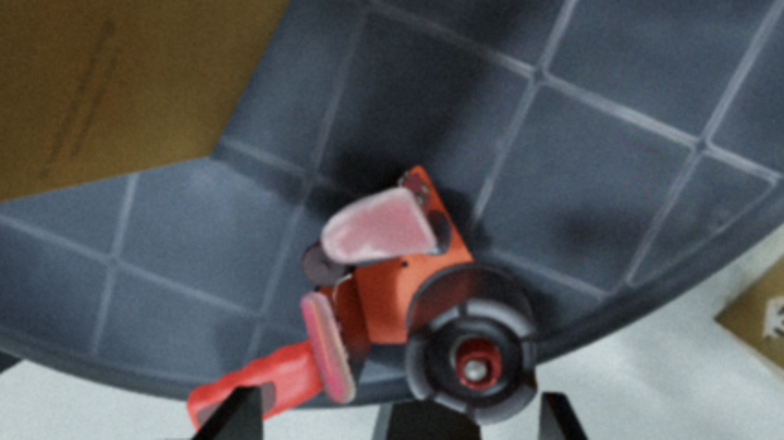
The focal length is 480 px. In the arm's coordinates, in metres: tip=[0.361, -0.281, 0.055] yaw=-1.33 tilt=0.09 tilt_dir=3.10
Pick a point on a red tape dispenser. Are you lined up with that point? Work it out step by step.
Red tape dispenser: pixel (472, 359)
Going straight down, the gripper lands at: (426, 269)
Gap right in the picture ≈ 0.028 m
Gap up in the picture ≈ -0.028 m
Picture right, in the arm's axes = (cos(yaw), sin(yaw)) = (cos(-1.33), sin(-1.33)) = (0.238, -0.971)
Picture up, in the arm's axes = (-sin(yaw), cos(yaw)) = (0.971, 0.238)
Move = gap right * picture right + gap up * picture up = 0.028 * (0.238, -0.971) + (-0.028) * (0.971, 0.238) = (-0.021, -0.034) m
New position = tip + move = (0.361, -0.281) + (-0.021, -0.034) = (0.340, -0.315) m
Distance to move = sqrt((-0.021)^2 + (-0.034)^2) = 0.040 m
Lined up (within 0.02 m)? 0.040 >= 0.02, so no
